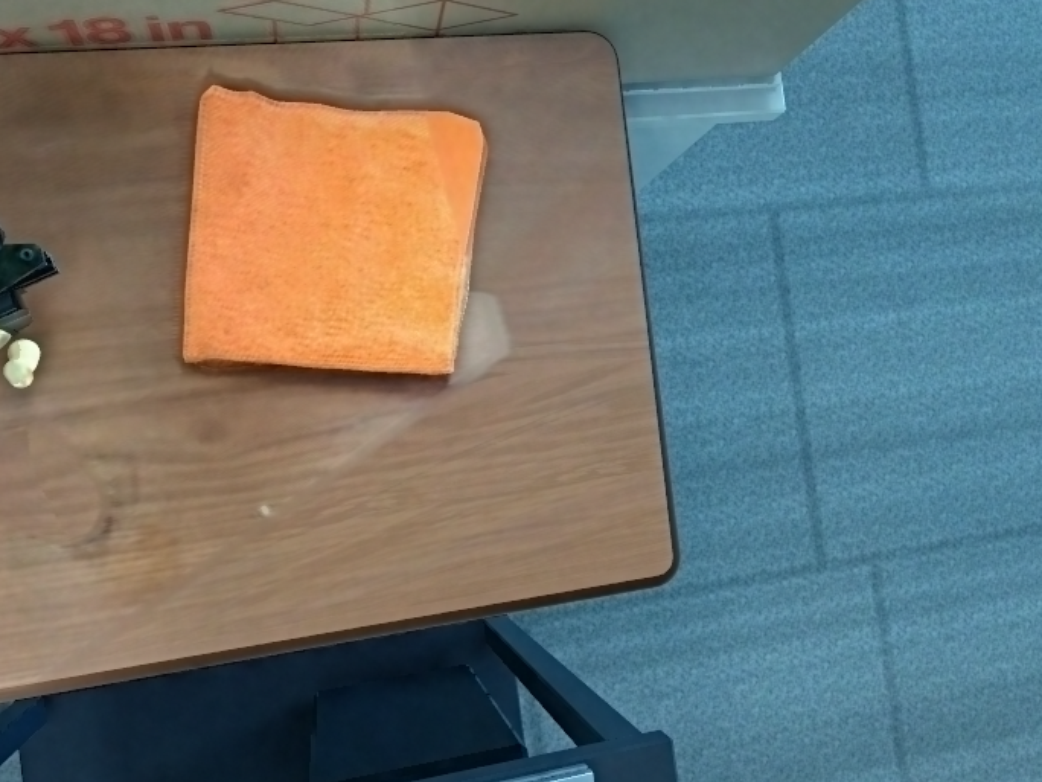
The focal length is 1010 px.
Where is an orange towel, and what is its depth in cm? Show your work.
Pixel: (310, 256)
Edge pixels: (190, 225), (471, 256)
Size in pixels = sqrt((471 - 190)^2 + (256 - 225)^2) = 283 px
Physical size: about 15.2 cm
Distance = focal length * physical size / size in pixels = 1010 * 15.2 / 283 = 54.2 cm
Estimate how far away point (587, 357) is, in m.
0.595
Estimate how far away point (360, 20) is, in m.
0.558
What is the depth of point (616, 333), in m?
0.600
